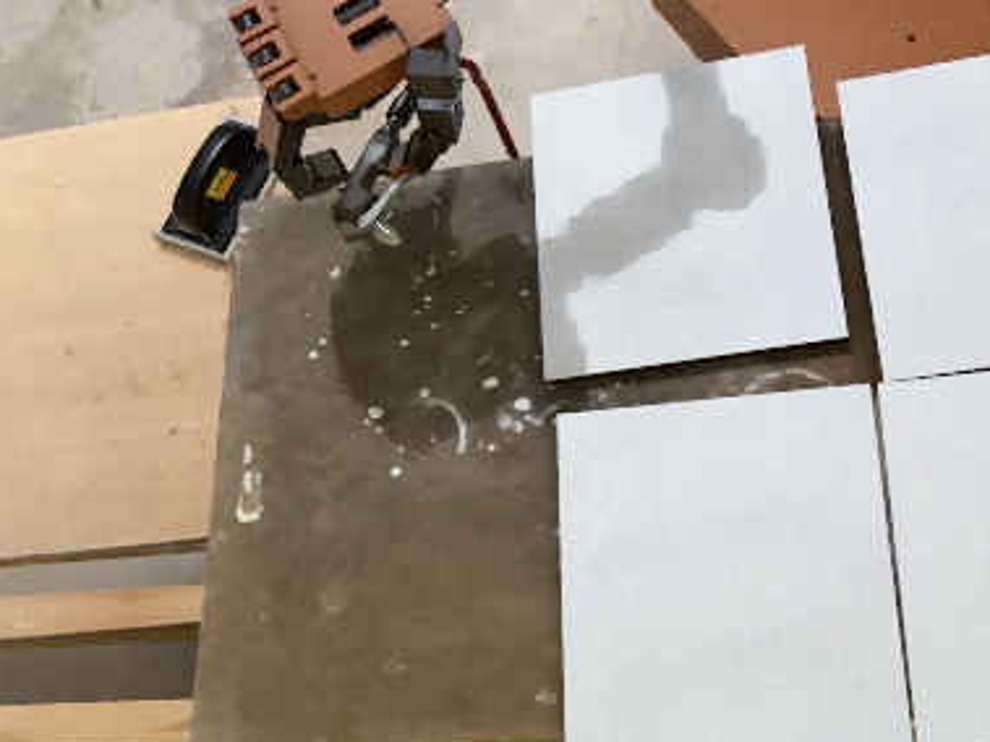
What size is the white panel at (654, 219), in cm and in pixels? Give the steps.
Real size ≈ 25.2 cm
Edges: (538, 237), (827, 193)
Size in pixels = √((827 - 538)² + (237 - 193)²) = 292 px
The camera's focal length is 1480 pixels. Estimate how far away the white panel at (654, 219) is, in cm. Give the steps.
Distance = focal length · real size / size in pixels = 1480 · 25.2 / 292 = 127.7 cm
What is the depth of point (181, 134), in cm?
180.3
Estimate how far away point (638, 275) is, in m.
1.271
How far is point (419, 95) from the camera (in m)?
1.184
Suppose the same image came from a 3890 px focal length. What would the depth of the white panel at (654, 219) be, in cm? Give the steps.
Distance = focal length · real size / size in pixels = 3890 · 25.2 / 292 = 335.7 cm
